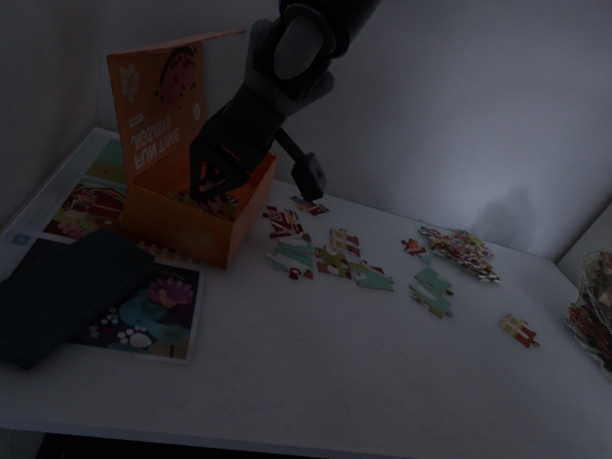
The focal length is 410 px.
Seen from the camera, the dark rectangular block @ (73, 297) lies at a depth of 32.4 cm.
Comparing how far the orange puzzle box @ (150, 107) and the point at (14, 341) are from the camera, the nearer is the point at (14, 341).
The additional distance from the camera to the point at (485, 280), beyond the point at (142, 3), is 13.2 cm.
